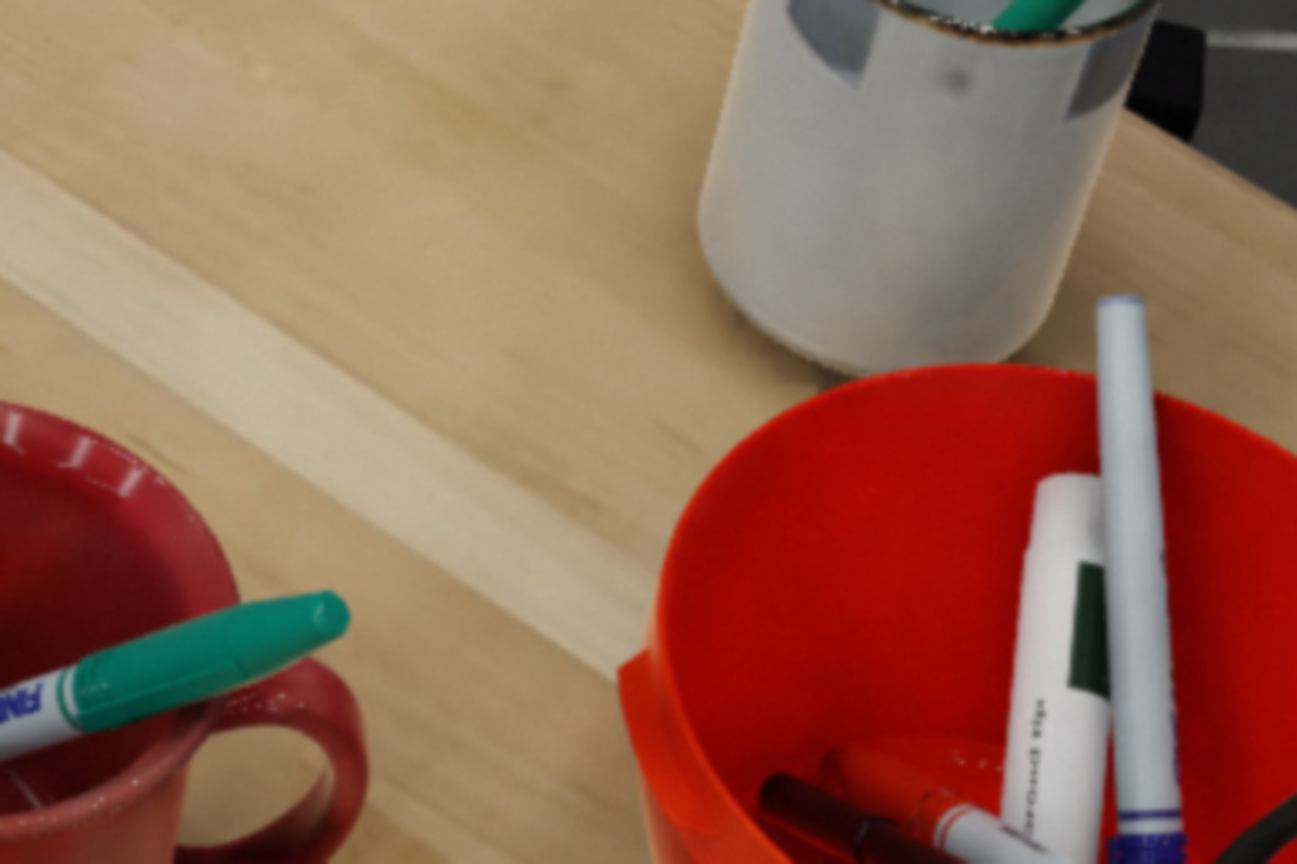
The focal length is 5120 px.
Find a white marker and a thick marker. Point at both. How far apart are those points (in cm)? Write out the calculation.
White marker: pixel (1135, 655), depth ≈ 84.1 cm
Thick marker: pixel (1048, 745), depth ≈ 83.8 cm
Difference across the image ≈ 2.0 cm
Depth difference = 84.1 − 83.8 = 0.3 cm
Total distance = √(difference across the image² + depth difference²) = √(2.0² + 0.3²) = 2.0 cm
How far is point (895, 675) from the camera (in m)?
0.886
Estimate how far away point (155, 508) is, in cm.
80.0
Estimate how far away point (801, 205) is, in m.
0.936
